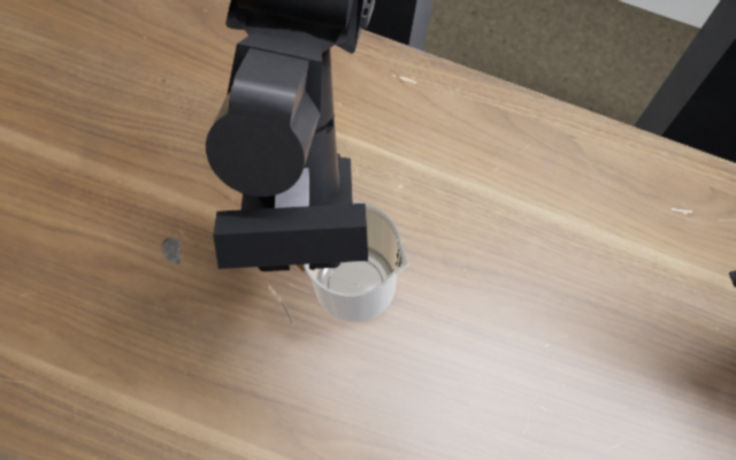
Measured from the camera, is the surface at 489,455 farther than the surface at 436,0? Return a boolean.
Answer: False
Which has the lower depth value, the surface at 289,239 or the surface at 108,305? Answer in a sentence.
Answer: The surface at 289,239 is nearer.
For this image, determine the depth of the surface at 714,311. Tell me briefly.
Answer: Looks like 87.8 cm.
